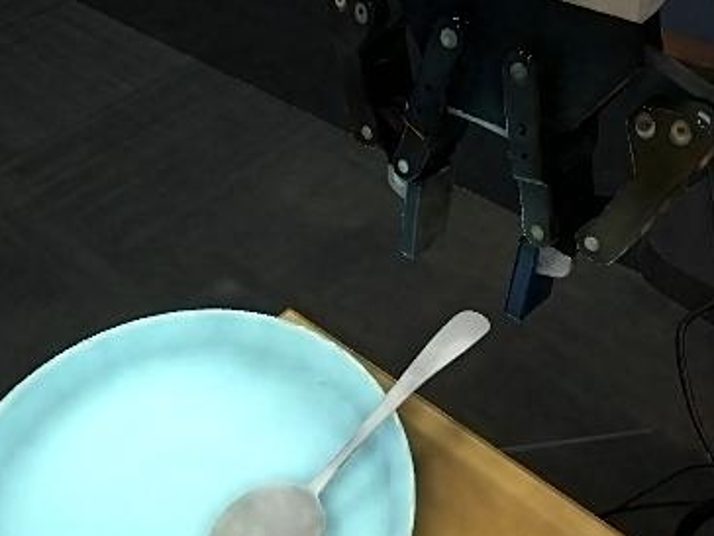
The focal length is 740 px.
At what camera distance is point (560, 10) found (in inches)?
8.10

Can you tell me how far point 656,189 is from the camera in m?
0.210

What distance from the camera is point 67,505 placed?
0.296 meters

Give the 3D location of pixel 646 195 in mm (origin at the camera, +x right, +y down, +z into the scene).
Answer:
(81, -20, 213)

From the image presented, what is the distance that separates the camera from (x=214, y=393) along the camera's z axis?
0.335 meters

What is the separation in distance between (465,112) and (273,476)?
0.164 metres

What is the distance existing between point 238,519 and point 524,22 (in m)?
0.204

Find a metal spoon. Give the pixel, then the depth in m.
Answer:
(254,533), 0.283 m

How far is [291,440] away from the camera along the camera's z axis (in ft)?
1.037

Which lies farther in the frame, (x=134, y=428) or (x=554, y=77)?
(x=134, y=428)

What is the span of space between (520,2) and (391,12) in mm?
56

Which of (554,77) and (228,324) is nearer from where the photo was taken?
(554,77)

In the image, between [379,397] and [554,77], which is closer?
[554,77]

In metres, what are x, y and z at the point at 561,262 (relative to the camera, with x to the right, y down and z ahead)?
(0.069, -0.002, 0.253)

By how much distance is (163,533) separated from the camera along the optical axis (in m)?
0.286

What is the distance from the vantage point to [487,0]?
21.9cm

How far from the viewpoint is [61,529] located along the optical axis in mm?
289

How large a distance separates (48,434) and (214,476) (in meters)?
0.081
